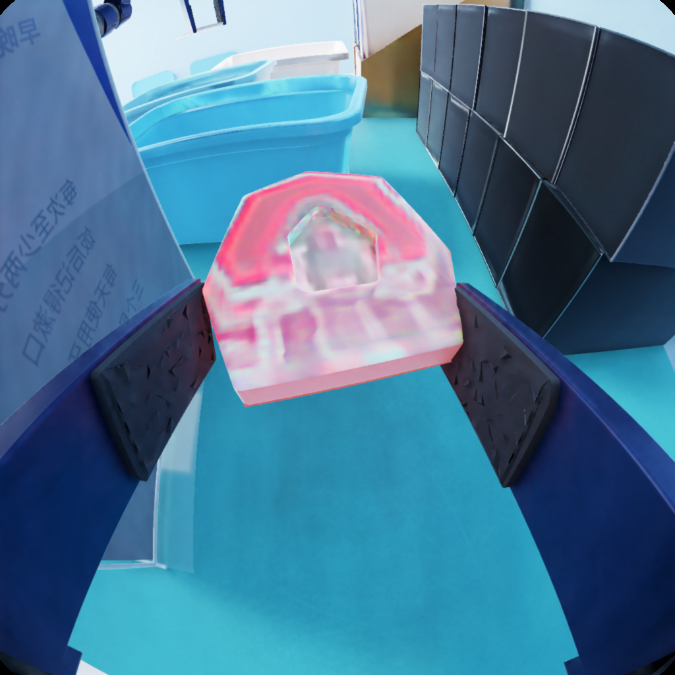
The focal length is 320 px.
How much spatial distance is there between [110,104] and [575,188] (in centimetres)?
24.9

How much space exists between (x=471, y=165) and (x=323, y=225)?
8.47 inches

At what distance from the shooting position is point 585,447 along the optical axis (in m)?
0.034

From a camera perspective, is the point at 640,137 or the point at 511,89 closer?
the point at 640,137

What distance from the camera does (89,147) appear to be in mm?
102

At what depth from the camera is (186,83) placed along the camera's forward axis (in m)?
0.355

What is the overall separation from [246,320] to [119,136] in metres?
0.153

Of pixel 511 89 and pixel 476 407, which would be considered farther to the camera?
pixel 511 89

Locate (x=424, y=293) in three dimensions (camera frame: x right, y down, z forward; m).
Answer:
(0.023, -0.012, 0.082)

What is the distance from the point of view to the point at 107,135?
0.114m

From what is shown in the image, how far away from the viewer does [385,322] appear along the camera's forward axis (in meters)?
0.077

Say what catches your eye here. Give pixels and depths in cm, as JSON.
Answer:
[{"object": "black box", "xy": [436, 123], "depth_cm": 30.6}]

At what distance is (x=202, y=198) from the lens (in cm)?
22.2

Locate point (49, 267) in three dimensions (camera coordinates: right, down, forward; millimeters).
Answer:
(-114, -28, 89)

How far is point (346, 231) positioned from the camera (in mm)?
102

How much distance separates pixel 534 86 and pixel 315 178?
5.99 inches

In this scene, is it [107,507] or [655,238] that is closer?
[107,507]

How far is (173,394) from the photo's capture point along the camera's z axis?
65 mm
